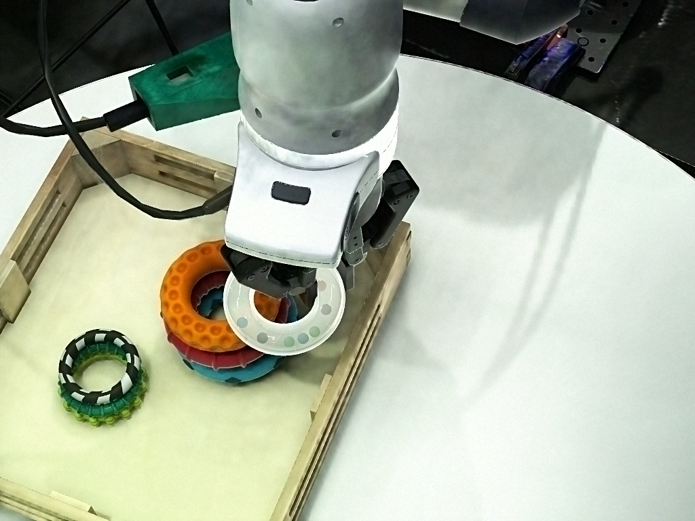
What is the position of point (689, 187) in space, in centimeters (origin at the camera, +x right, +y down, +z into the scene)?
(28.0, -6.0, 108.0)

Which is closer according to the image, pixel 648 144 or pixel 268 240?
pixel 268 240

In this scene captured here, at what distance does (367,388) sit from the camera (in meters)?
1.004

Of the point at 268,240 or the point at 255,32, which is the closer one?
the point at 255,32

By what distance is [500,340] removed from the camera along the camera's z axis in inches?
40.14

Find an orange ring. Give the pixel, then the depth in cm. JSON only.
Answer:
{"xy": [183, 311], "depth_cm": 94.7}

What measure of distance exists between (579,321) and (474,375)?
94mm

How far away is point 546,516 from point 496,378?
0.368 ft

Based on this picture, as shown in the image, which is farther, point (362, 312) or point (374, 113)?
point (362, 312)

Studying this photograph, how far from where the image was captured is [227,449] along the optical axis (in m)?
0.981

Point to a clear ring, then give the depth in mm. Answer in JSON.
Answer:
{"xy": [315, 323], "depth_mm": 890}

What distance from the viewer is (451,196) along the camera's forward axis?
1082 mm

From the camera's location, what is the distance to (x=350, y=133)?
698mm

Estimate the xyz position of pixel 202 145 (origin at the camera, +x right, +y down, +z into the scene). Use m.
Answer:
(-0.122, -0.097, 1.112)

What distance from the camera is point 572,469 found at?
3.179 feet

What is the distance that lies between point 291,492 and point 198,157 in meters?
0.286

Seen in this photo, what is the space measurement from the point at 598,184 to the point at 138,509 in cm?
45.1

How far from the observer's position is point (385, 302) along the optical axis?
101.2 cm

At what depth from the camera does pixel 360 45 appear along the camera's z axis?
2.082ft
